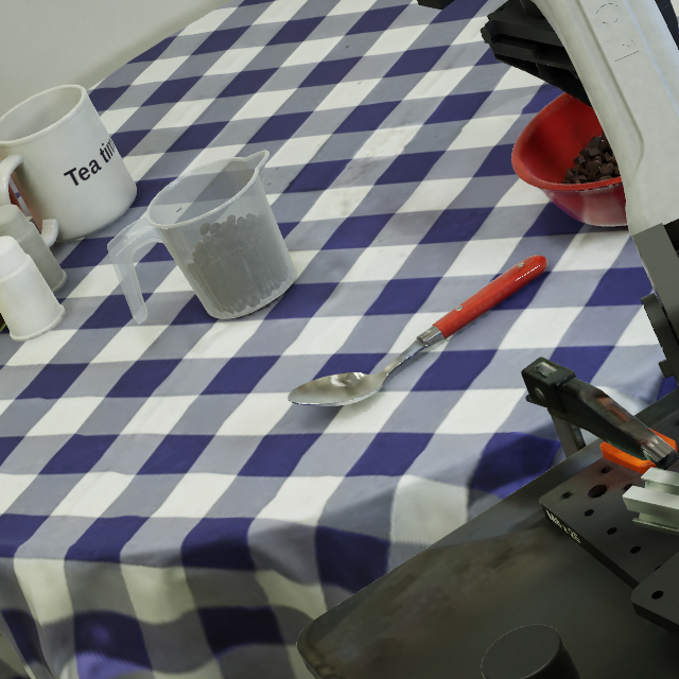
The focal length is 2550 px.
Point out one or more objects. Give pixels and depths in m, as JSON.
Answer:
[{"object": "translucent container", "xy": [215, 226], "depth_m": 1.715}, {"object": "white mug", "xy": [59, 138], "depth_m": 1.944}, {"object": "spoon", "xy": [491, 294], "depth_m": 1.617}]

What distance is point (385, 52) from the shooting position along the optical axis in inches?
80.47

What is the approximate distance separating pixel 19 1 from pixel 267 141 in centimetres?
45.9

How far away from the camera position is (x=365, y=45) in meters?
2.07

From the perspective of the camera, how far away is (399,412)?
5.130ft

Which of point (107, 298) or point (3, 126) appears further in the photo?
point (3, 126)

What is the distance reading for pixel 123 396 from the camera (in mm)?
1734

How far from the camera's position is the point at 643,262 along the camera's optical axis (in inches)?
46.45

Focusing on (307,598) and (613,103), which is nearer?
(613,103)

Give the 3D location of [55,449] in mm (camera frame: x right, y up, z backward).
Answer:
(-190, -74, -1711)

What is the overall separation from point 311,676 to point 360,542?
0.15 m

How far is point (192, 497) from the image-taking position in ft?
5.19

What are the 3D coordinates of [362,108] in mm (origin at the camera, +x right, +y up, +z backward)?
(18, 178, -1970)

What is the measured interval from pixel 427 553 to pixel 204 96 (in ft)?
2.71

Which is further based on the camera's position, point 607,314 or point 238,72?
point 238,72

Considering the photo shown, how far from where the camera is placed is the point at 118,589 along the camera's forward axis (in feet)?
5.17

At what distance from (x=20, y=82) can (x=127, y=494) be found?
0.84 meters

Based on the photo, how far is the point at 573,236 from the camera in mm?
1659
